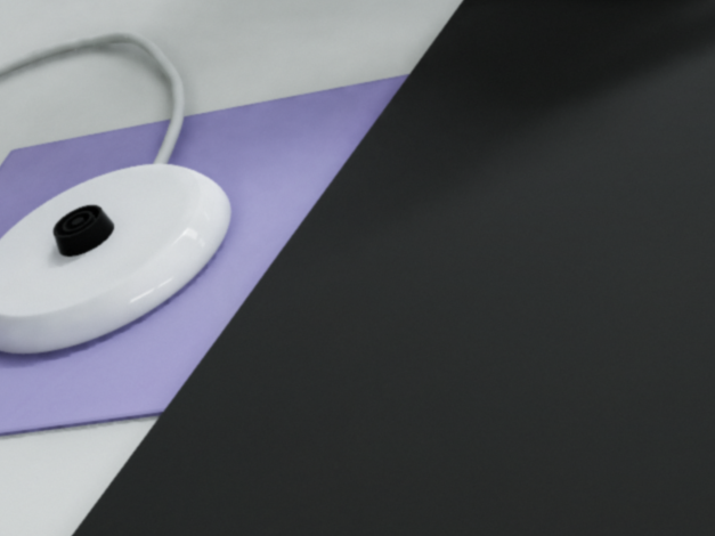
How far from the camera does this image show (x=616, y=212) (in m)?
1.285

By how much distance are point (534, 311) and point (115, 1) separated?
0.553m

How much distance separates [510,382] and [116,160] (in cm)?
40.0

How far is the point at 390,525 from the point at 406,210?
237 mm

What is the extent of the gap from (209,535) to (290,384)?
9.7 cm

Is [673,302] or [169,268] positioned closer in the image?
[673,302]

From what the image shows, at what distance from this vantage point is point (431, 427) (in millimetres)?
1204

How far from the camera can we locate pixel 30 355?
1.413 meters

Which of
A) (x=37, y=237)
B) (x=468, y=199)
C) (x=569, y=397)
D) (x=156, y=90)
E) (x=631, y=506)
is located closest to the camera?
(x=631, y=506)

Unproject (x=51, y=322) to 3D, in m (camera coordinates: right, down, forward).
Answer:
(-0.142, 0.025, 1.400)

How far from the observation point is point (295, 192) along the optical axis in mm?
1440

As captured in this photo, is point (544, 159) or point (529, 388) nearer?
point (529, 388)

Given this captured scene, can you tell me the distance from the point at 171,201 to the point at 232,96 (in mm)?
134

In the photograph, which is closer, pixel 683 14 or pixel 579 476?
pixel 579 476

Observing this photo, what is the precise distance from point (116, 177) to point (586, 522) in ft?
1.482

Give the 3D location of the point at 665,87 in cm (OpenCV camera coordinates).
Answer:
(13.7, -8.1, 135.7)

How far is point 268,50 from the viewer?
1590 millimetres

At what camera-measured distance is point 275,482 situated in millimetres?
1216

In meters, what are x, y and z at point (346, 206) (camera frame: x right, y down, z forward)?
(-0.005, -0.028, 1.386)

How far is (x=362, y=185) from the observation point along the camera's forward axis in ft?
4.583

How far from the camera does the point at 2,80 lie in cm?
170.2

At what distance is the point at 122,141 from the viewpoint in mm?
1565

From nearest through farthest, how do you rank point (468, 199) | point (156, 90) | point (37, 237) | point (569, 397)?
point (569, 397) < point (468, 199) < point (37, 237) < point (156, 90)
